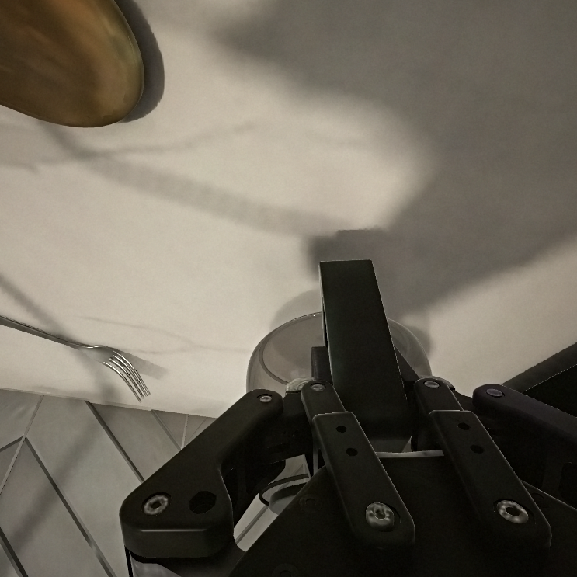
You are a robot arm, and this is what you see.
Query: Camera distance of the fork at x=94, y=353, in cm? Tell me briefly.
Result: 30.5 cm, roughly.
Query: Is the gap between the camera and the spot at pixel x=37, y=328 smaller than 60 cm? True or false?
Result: true
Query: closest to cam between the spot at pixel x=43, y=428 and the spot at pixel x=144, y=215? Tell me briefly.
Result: The spot at pixel x=144, y=215, by the look of it.
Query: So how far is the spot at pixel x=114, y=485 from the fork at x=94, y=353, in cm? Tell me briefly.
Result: Roughly 13.9 cm.
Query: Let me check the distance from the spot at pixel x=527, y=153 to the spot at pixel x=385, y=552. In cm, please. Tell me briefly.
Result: Roughly 19.8 cm in a straight line.
